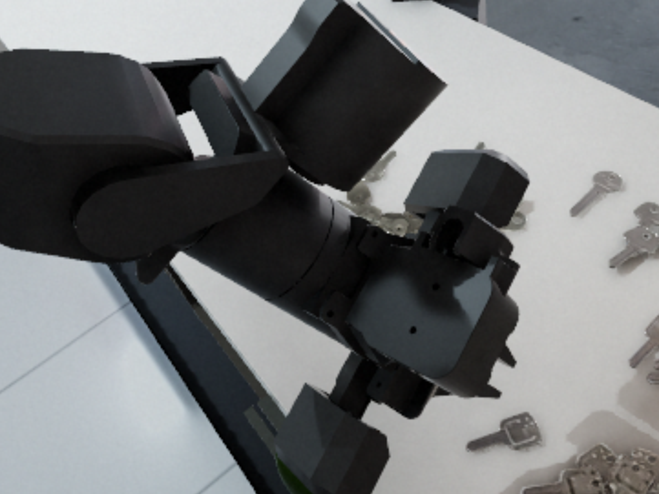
Q: how far away is the single square head key at (517, 434) from the camera in this shot
Use a full sentence.
A: From the look of it, the single square head key at (517, 434) is 41.1 cm from the camera.
Q: Depth estimate for point (325, 30), please. Use a full sentence.
A: In this image, the depth of point (325, 30) is roughly 23.4 cm.
Q: please estimate depth for point (605, 416)
Use a full sentence.
A: From the look of it, point (605, 416) is 40.9 cm from the camera.
Q: Can you see whether point (258, 391) or point (371, 55) is farther from the camera? Use a full sentence.
A: Looking at point (258, 391) and point (371, 55), the one further back is point (258, 391).
